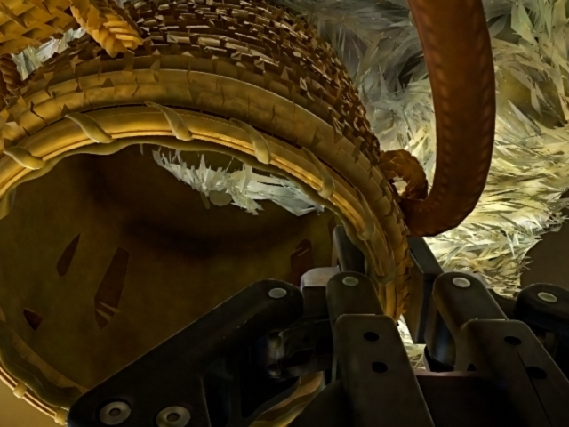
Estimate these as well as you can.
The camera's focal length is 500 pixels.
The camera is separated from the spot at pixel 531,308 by 0.12 meters.
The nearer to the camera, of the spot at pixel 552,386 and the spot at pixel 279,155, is the spot at pixel 552,386.
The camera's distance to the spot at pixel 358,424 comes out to 0.07 meters.
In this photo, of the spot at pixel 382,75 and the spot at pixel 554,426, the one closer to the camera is the spot at pixel 554,426.
